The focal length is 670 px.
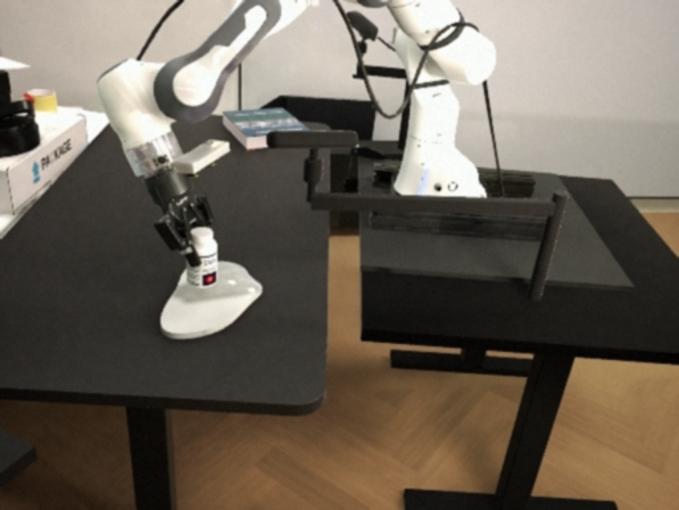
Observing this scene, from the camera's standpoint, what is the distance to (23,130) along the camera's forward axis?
62.25 inches

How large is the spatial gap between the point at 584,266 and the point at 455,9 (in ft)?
2.02

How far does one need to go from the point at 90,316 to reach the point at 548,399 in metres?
1.01

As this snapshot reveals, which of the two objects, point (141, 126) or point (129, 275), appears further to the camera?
point (129, 275)

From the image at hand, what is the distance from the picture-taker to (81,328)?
1.17 m

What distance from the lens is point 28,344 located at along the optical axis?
1119mm

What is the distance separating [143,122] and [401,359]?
139.3cm

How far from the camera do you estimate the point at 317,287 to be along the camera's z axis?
1347 mm

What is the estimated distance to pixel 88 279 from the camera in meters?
1.30

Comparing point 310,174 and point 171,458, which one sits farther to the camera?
point 171,458

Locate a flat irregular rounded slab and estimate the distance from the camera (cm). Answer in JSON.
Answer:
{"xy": [183, 311], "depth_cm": 121.6}

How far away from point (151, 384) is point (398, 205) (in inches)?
20.64

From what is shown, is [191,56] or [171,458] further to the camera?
[171,458]

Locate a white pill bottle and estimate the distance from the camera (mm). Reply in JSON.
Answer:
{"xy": [210, 275], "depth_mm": 1200}

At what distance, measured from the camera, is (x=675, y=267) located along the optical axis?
1524mm

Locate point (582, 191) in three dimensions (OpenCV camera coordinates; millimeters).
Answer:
(685, -177, 1874)

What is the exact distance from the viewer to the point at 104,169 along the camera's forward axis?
1769 mm

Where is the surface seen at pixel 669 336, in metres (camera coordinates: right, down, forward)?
(0.631, 0.156, 1.277)

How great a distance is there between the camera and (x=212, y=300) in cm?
125.3
